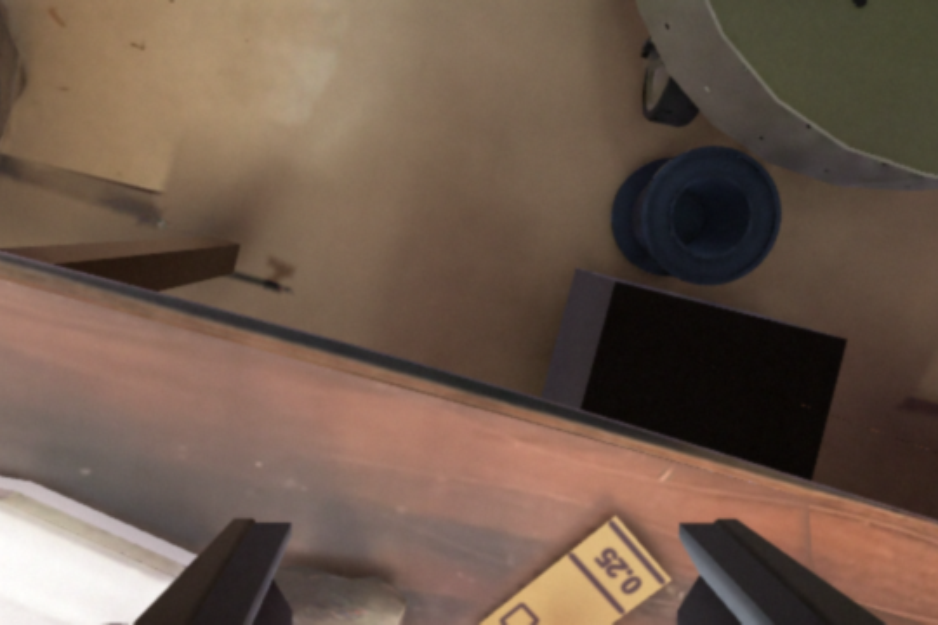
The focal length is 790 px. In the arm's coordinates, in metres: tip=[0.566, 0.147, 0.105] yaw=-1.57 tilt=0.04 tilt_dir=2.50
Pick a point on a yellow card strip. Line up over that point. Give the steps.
Yellow card strip: at (596, 563)
Spot straight below the gripper: (465, 421)
Offset right in the picture: about 0.048 m
Offset up in the picture: about -0.051 m
Picture right, in the arm's axes = (cos(yaw), sin(yaw)) = (cos(-1.57), sin(-1.57)) = (0.001, -1.000)
Picture up, in the arm's axes = (-sin(yaw), cos(yaw)) = (1.000, 0.001)
Move = offset right * picture right + offset up * picture up = 0.048 * (0.001, -1.000) + (-0.051) * (1.000, 0.001) = (-0.051, -0.048) m
New position = tip + move = (0.566, 0.147) + (-0.051, -0.048) = (0.515, 0.099) m
Length of the move = sqrt((-0.051)^2 + (-0.048)^2) = 0.070 m
Lined up to begin with (within 0.02 m)? 0.070 >= 0.02, so no
